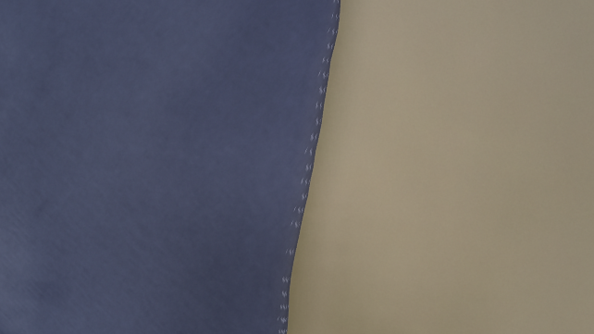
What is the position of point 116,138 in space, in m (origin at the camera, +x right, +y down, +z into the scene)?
(-0.046, -0.007, 0.202)

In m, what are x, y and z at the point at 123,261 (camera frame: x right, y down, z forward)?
(-0.044, 0.024, 0.202)

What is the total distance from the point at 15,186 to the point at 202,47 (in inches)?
2.48

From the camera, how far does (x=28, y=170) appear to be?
0.683ft

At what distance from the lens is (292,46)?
7.57 inches

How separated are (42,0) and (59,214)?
0.056 meters

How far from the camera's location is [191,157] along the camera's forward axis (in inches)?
7.75

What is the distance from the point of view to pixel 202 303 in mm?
197

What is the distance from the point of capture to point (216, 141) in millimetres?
195

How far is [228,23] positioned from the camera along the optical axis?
0.641ft

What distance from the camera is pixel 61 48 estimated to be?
0.675 ft

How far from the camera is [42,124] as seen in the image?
20.7 cm

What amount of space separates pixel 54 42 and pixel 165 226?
0.057m

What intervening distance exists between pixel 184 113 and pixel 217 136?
0.010 metres

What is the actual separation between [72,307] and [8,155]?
0.143 ft

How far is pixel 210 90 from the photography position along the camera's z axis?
0.642ft

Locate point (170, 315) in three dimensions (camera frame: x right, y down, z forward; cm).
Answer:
(-3.2, 3.7, 19.9)

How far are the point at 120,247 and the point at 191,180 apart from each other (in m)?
0.026
